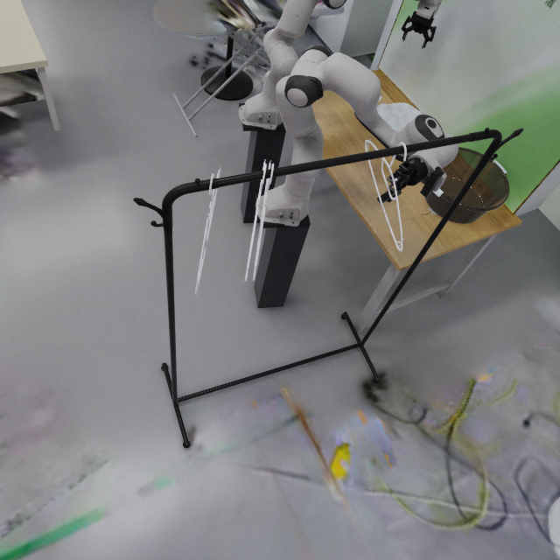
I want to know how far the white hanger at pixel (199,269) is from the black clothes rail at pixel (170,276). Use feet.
0.8 feet
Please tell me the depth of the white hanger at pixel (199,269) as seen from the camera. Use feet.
4.0 feet
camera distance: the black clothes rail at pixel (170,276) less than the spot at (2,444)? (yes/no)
yes
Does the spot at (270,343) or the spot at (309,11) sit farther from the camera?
the spot at (270,343)
